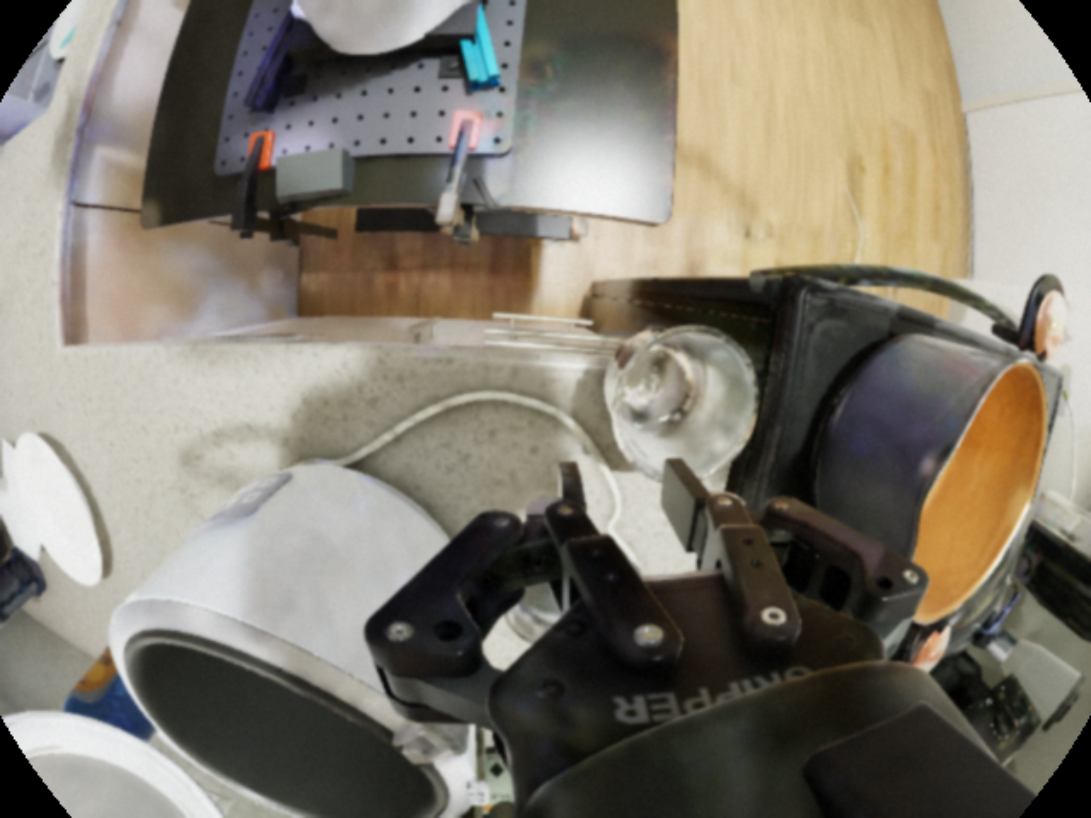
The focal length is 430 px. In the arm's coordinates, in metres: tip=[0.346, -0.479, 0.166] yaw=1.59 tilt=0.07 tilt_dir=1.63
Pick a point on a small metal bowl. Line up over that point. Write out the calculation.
Small metal bowl: pixel (689, 375)
Spot straight below the gripper: (565, 385)
Gap right in the picture ≈ 0.103 m
Gap up in the picture ≈ 0.007 m
Picture right, in the arm's axes = (cos(yaw), sin(yaw)) = (cos(1.59), sin(1.59)) = (-0.019, 1.000)
Picture up, in the arm's axes = (-sin(yaw), cos(yaw)) = (-1.000, -0.019)
Move = gap right × picture right + gap up × picture up = 0.103 × (-0.019, 1.000) + 0.007 × (-1.000, -0.019) = (-0.009, 0.103) m
Target = tip + move = (0.346, -0.479) + (-0.009, 0.103) = (0.337, -0.376) m
Length of the move = √((-0.009)² + 0.103²) = 0.103 m
Already lined up (within 0.02 m)? 0.103 ≥ 0.02, so no
